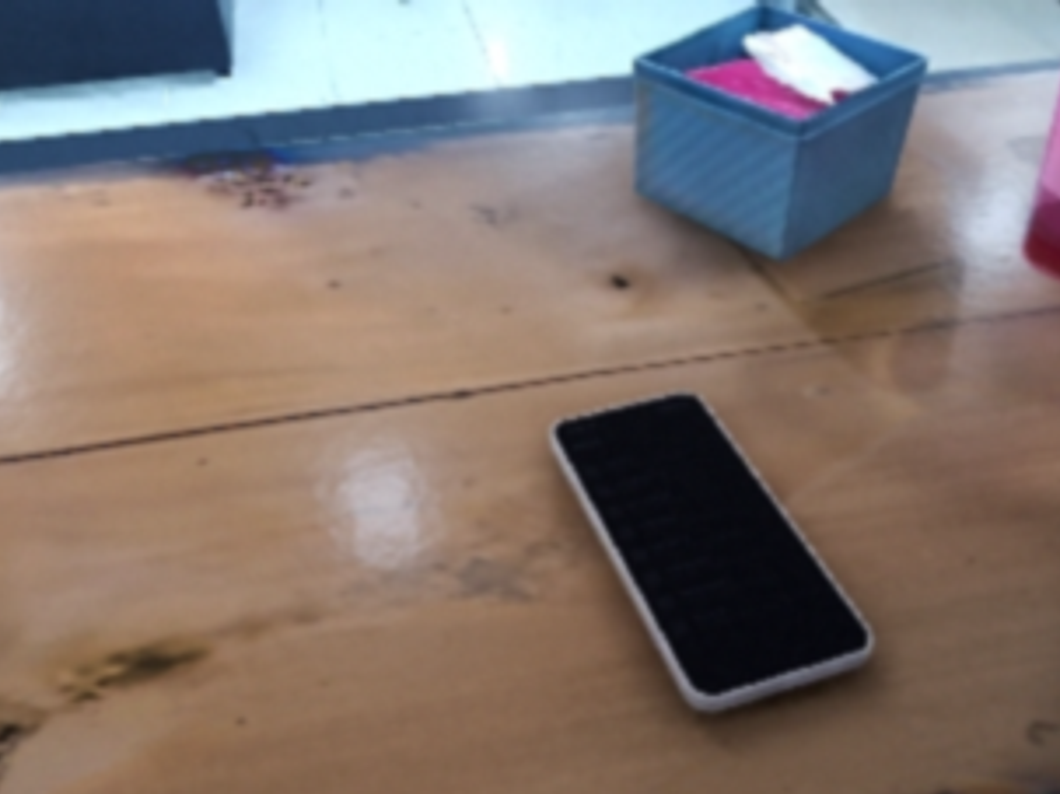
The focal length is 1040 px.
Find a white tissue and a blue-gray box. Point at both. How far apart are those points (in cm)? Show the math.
White tissue: at (792, 57), depth ≈ 59.5 cm
Blue-gray box: at (690, 148), depth ≈ 58.8 cm
Gap across the image ≈ 8.0 cm
Depth gap = 59.5 − 58.8 = 0.7 cm
Straight-line distance = √(gap across the image² + depth gap²) = √(8.0² + 0.7²) = 8.0 cm
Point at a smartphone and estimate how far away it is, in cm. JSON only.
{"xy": [753, 575], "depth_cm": 40.6}
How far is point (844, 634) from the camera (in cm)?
38.5
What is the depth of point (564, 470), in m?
0.459
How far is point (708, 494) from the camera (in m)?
0.439
